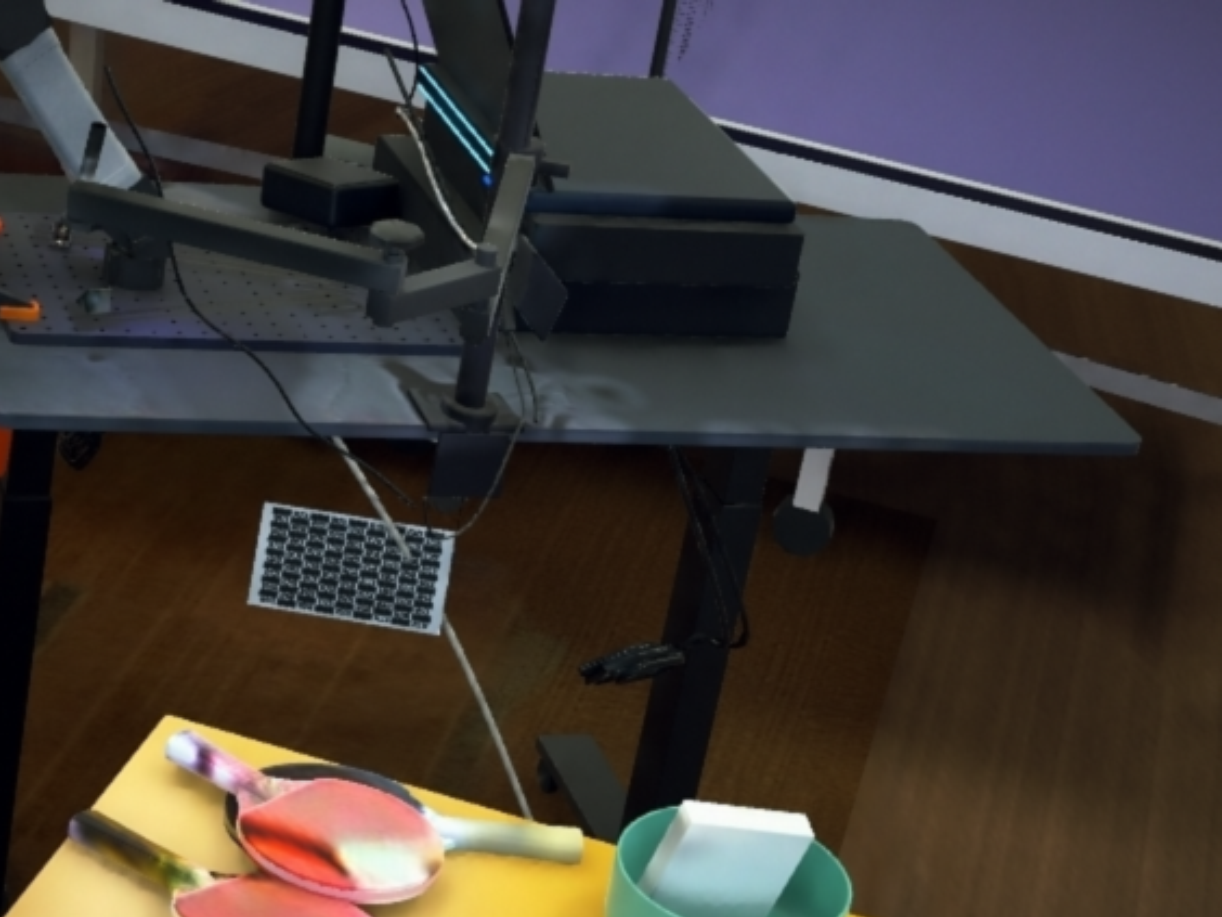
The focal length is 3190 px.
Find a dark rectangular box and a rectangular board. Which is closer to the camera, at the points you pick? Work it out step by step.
Dark rectangular box: pixel (750, 278), depth ≈ 325.2 cm
Rectangular board: pixel (293, 562), depth ≈ 362.2 cm
Compare the depths: 325.2 < 362.2
Closer: dark rectangular box
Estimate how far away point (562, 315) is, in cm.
325.8
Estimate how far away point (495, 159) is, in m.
2.928
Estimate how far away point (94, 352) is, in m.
3.032
